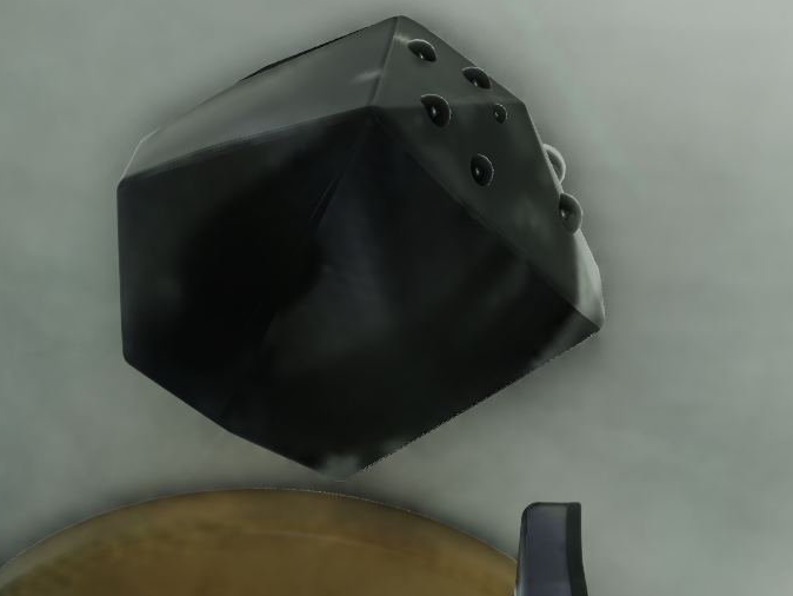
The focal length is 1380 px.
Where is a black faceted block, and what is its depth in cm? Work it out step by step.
Pixel: (311, 336)
Edge pixels: (138, 371), (539, 136)
Size in the image = √((539 − 138)² + (371 − 136)²) = 465 px
True size ≈ 7.4 cm
Distance from the camera = focal length × true size ÷ size in the image = 1380 × 7.4 ÷ 465 = 22.0 cm
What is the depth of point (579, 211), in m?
0.232
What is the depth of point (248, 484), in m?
0.287
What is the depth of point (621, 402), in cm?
27.9
